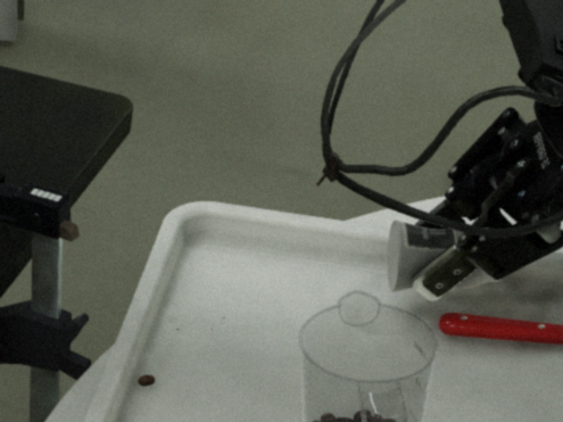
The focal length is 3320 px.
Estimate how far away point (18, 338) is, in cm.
206.5
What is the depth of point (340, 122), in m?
3.679
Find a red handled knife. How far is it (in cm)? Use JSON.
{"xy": [529, 331], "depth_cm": 209.1}
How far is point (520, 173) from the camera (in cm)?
202.8
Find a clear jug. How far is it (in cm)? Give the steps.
Position in the image: (341, 356)
Opposite edges: (301, 388), (424, 414)
Span in pixels = sqrt((424 - 301)**2 + (414 - 388)**2) = 126 px
Physical span ~ 7.3 cm
Depth = focal length * physical span / span in pixels = 3320 * 7.3 / 126 = 192.3 cm
